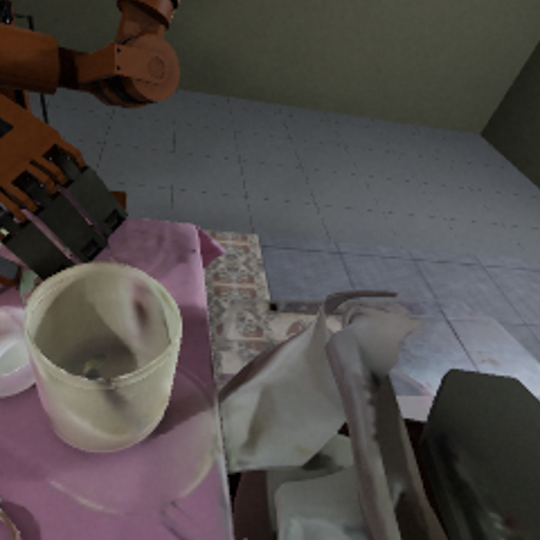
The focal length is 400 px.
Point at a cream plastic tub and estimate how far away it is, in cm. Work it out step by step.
Pixel: (70, 298)
Edges: (103, 261), (103, 452)
Apparent size = 452 − 261 = 191 px
Physical size ≈ 16.9 cm
Distance = focal length × physical size / apparent size = 400 × 16.9 / 191 = 35.4 cm
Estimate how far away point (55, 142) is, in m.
0.362
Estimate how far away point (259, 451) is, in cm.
40.7
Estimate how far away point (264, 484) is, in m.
0.482
